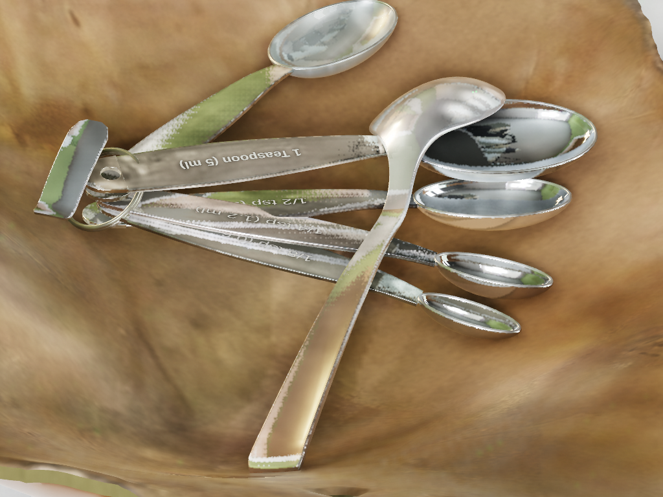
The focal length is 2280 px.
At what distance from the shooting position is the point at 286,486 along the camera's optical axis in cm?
41.9

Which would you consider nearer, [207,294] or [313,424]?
[313,424]

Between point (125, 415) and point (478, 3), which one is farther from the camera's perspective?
point (478, 3)

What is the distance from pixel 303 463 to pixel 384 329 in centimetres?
6.7

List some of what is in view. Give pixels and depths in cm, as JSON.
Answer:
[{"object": "teaspoon", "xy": [435, 113], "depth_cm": 55.7}]

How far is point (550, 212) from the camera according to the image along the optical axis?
0.551 m

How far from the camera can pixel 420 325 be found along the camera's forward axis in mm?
538

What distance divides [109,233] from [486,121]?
4.02 inches

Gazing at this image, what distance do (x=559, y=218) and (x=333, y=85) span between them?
8.8 centimetres

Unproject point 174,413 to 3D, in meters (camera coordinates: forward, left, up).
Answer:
(0.500, 0.035, -0.036)

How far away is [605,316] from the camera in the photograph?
0.516 meters

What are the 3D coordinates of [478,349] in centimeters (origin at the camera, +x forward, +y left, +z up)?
(52.4, -3.4, -2.3)

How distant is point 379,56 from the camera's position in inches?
24.67

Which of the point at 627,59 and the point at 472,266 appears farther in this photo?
the point at 627,59

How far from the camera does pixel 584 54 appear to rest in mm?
611

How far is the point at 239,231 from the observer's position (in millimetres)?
534

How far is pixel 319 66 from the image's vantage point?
1.959 feet

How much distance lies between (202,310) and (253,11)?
0.124 meters
